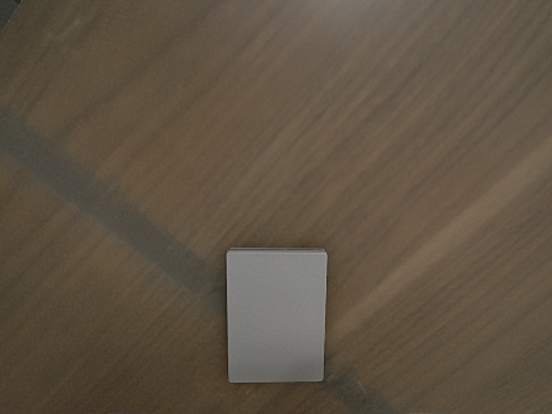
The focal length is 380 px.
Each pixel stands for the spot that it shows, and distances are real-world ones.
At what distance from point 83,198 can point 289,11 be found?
13.2 cm

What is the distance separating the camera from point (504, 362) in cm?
21.7

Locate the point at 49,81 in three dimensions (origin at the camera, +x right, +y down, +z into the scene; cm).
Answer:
(-10.3, -5.7, 17.2)

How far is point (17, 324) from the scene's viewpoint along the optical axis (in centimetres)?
21.3

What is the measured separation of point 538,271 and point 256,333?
0.506ft

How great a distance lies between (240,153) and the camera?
0.181m

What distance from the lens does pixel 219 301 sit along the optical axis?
0.207 meters

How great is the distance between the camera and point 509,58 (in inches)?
6.52

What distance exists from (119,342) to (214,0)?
0.610 ft

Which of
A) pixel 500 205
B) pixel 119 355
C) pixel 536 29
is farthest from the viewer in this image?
pixel 119 355

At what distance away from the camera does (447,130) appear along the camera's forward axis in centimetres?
17.6

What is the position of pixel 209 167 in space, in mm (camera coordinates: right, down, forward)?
(-33, -19, 183)

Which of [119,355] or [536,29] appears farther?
[119,355]

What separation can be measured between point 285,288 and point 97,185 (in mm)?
108

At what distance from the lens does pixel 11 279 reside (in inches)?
8.04

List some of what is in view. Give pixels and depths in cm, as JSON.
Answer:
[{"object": "thin rectangular slab", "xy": [291, 336], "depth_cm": 20.5}]

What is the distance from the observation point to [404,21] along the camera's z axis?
16.2 centimetres

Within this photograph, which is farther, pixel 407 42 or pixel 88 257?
pixel 88 257
